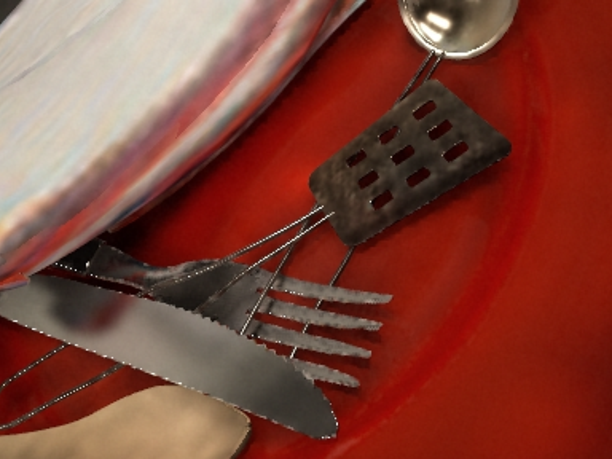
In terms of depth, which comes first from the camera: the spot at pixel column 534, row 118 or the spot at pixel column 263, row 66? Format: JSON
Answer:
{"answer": "spot at pixel column 534, row 118"}
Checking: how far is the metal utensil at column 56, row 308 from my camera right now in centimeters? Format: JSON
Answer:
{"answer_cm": 16.0}
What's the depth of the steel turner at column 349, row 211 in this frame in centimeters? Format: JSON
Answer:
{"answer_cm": 14.5}
